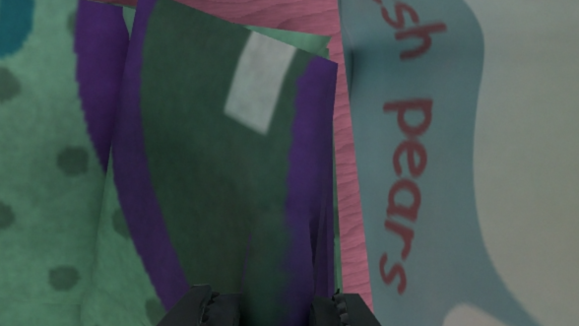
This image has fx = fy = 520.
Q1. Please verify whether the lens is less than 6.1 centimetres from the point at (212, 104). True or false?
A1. False.

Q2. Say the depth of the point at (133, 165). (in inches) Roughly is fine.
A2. ~5 inches.

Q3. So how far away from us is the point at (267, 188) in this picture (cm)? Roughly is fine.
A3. ~10 centimetres.

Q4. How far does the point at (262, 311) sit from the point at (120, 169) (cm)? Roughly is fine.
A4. ~7 centimetres.

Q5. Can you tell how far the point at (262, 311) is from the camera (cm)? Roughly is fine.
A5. ~8 centimetres.

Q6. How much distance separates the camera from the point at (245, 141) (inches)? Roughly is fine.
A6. ~4 inches.

